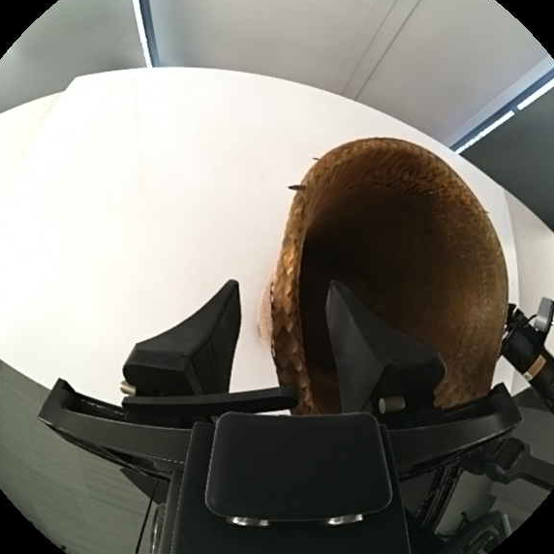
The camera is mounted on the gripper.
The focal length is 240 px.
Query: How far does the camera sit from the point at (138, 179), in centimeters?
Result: 34.4 centimeters from the camera.
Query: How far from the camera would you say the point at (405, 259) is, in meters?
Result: About 0.278 meters from the camera.
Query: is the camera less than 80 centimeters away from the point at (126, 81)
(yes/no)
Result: Yes.
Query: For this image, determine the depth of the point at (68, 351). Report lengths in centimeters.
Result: Estimated at 28.2 centimeters.
